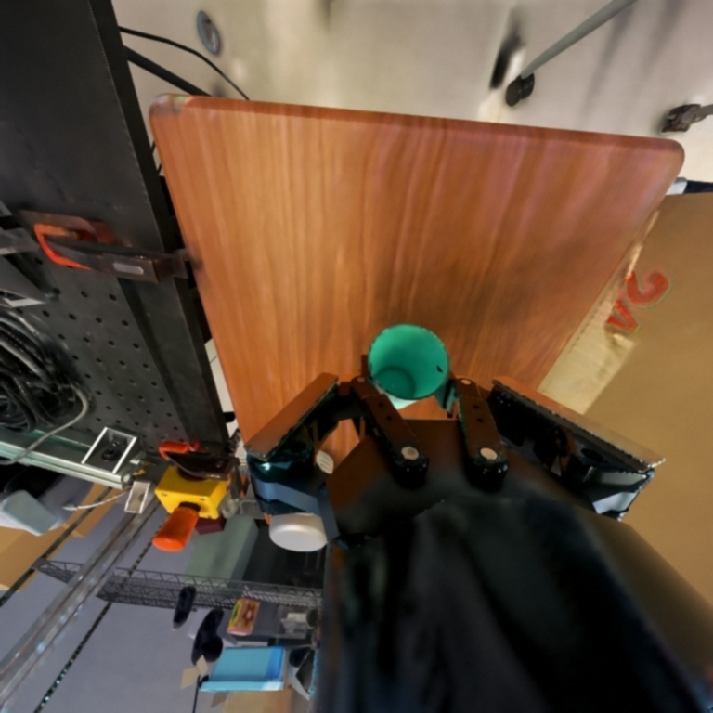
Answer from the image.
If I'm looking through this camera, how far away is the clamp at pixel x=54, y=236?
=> In camera coordinates, the clamp at pixel x=54, y=236 has a depth of 17.0 cm.
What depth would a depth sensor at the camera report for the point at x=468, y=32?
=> Measured from the camera, the point at x=468, y=32 is 58.6 cm away.
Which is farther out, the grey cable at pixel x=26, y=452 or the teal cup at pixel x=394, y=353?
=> Of the grey cable at pixel x=26, y=452 and the teal cup at pixel x=394, y=353, the more distant from the viewpoint is the grey cable.
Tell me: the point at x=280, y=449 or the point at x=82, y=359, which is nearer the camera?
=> Weighing the point at x=280, y=449 against the point at x=82, y=359 for camera distance, the nearer is the point at x=280, y=449.
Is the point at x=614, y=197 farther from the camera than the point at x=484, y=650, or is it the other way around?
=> Depth comparison of the point at x=614, y=197 and the point at x=484, y=650: the farther is the point at x=614, y=197.
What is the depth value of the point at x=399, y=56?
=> By my estimate, the point at x=399, y=56 is 61.3 cm from the camera.
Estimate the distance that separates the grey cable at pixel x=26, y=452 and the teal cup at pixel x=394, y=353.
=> Taking depth into account, the grey cable at pixel x=26, y=452 and the teal cup at pixel x=394, y=353 are 44.6 cm apart.
